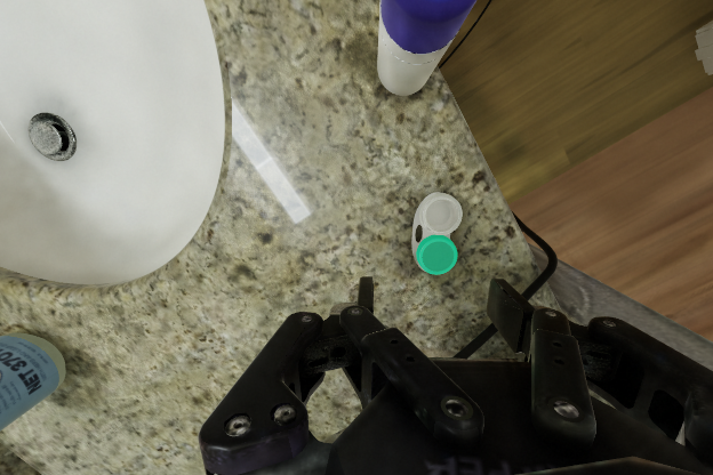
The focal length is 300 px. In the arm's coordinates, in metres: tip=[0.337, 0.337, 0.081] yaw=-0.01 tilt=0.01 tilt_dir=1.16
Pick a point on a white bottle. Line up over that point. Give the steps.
White bottle: at (399, 69)
Going straight down, the gripper lands at: (413, 251)
Offset right in the image ≈ -0.020 m
Offset up in the image ≈ 0.115 m
Image right, in the arm's axes = (cos(yaw), sin(yaw)) = (cos(-0.01), sin(-0.01)) = (1.000, -0.010)
Image up, in the arm's axes = (-sin(yaw), cos(yaw)) = (0.010, 1.000)
Move = offset right · image right + offset up · image up = -0.020 · (1.000, -0.010) + 0.115 · (0.010, 1.000) = (-0.019, 0.115) m
New position = tip + move = (0.337, 0.337) + (-0.019, 0.115) = (0.318, 0.452) m
Length of the move = √((-0.019)² + 0.115²) = 0.117 m
Lined up before the move (within 0.02 m)? 0.117 ≥ 0.02, so no
